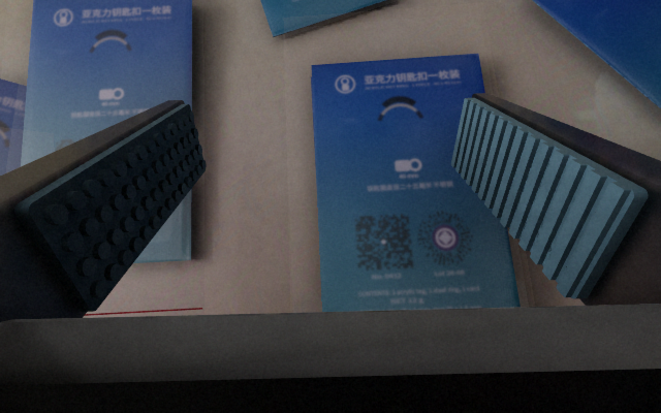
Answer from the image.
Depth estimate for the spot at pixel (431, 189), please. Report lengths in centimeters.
13.4 centimeters
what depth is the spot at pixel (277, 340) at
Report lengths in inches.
0.9 inches
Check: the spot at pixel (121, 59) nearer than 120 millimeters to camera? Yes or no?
No
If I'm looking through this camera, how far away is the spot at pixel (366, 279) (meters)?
0.128 meters
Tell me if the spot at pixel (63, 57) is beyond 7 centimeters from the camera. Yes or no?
Yes
